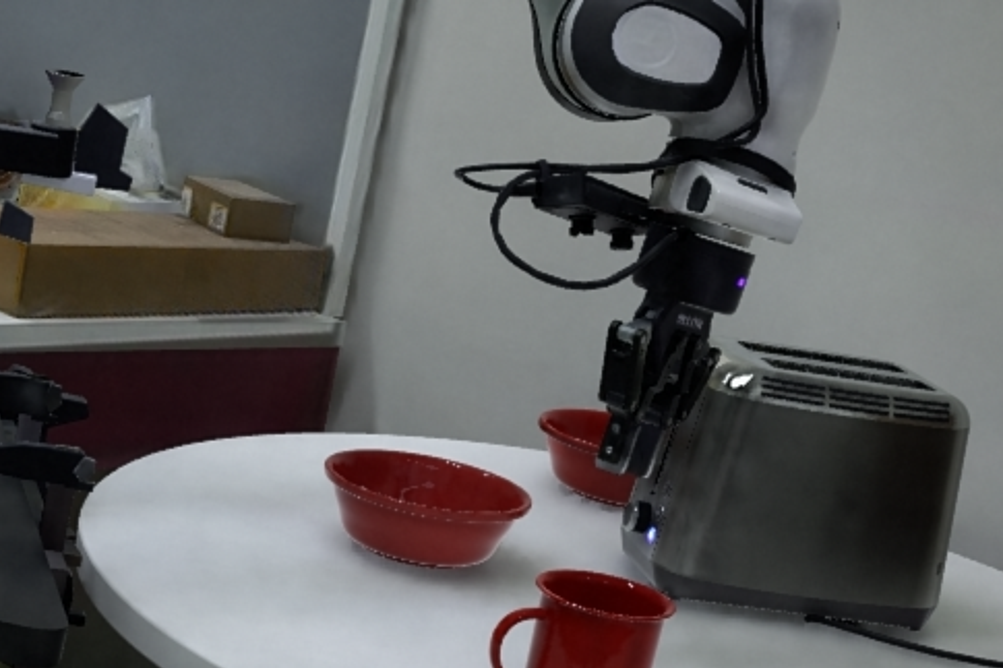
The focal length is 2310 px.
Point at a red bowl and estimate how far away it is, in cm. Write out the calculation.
Pixel: (462, 532)
Opposite edges: (335, 496), (512, 525)
Size in pixels = sqrt((512 - 335)^2 + (525 - 496)^2) = 179 px
Real size ≈ 13.7 cm
Distance from the camera = focal length * real size / size in pixels = 2310 * 13.7 / 179 = 176.8 cm
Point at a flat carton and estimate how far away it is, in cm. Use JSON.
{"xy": [174, 282], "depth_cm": 252.8}
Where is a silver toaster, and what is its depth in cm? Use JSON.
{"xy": [803, 524], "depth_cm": 177.6}
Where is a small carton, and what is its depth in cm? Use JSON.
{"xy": [201, 205], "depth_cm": 269.0}
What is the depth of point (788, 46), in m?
1.508
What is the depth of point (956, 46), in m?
2.143
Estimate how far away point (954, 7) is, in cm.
214.1
